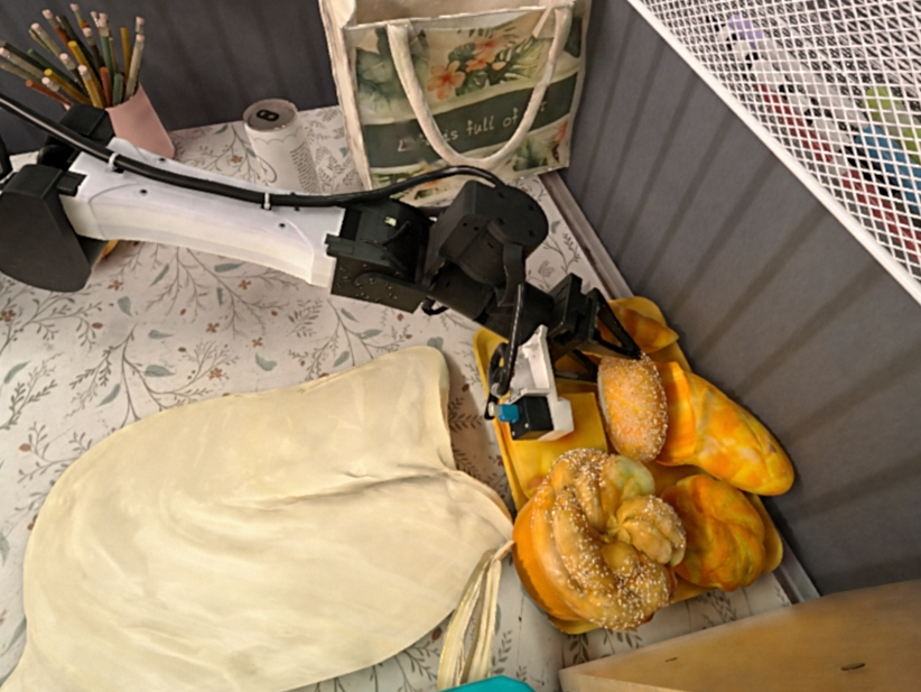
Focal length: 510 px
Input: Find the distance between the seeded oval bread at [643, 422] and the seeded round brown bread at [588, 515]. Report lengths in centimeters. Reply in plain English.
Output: The distance from the seeded oval bread at [643, 422] to the seeded round brown bread at [588, 515] is 11.1 centimetres.
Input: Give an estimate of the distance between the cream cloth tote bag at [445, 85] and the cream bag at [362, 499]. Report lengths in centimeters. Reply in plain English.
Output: The actual distance between the cream cloth tote bag at [445, 85] and the cream bag at [362, 499] is close to 42.7 centimetres.
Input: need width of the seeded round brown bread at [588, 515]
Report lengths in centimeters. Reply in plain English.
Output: The real width of the seeded round brown bread at [588, 515] is about 13.1 centimetres.
